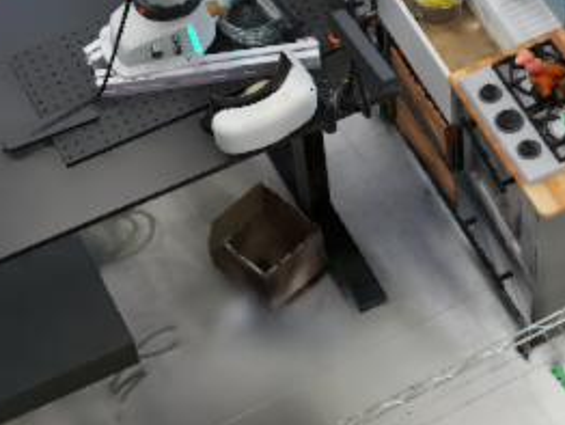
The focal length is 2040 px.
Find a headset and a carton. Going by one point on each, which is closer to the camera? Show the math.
Headset: at (240, 128), depth: about 379.0 cm
Carton: at (268, 253), depth: about 459.3 cm
Comparison: 379.0 < 459.3
Answer: headset
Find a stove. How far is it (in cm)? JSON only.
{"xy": [518, 126], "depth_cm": 402.4}
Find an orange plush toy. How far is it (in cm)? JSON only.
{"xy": [550, 76], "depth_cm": 404.0}
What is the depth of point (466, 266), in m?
4.555
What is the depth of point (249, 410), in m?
4.373
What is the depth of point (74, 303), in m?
4.370
